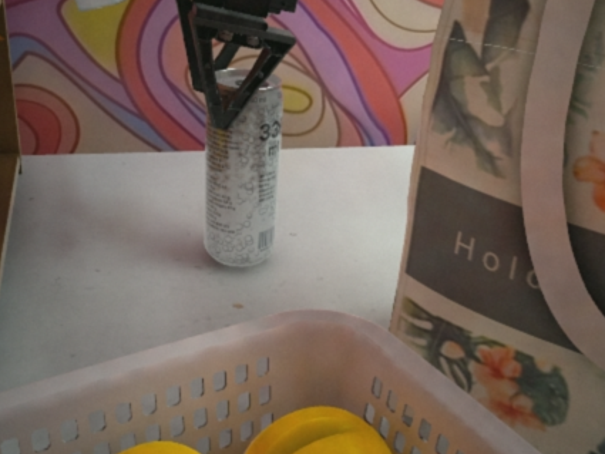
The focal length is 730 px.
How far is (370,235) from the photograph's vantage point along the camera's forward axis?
2.138 ft

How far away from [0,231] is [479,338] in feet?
1.239

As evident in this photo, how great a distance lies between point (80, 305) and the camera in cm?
52.3

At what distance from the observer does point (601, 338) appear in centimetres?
31.5

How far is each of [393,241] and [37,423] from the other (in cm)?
41.3

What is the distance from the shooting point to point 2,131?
69.2 cm

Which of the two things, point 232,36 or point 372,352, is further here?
point 232,36

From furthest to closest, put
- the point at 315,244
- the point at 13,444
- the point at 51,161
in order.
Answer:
the point at 51,161 > the point at 315,244 > the point at 13,444

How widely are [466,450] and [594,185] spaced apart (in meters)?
0.126

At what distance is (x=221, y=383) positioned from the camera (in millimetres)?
456

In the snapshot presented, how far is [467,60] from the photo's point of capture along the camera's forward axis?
33.9 centimetres

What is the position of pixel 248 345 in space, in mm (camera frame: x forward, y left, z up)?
(321, 24, -52)

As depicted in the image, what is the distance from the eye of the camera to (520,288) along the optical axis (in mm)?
344

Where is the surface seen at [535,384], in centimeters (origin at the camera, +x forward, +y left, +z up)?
(36.7, -12.0, -8.2)

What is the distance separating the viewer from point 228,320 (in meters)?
0.517

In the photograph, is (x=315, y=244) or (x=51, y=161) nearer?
(x=315, y=244)

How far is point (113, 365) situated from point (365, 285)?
11.95 inches
